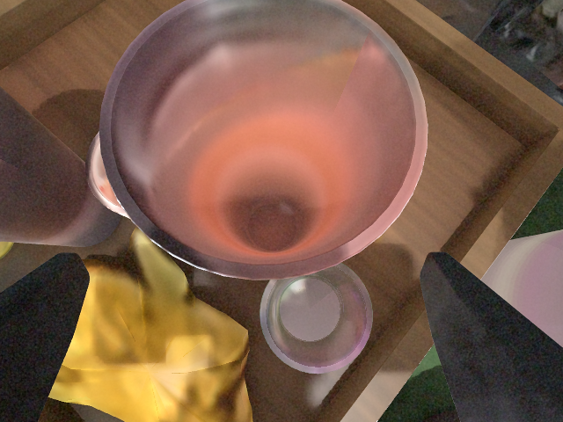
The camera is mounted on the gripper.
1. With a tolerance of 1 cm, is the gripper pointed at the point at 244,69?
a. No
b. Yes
a
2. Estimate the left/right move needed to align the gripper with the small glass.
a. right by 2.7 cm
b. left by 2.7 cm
a
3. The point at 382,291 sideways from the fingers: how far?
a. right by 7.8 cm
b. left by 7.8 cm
a
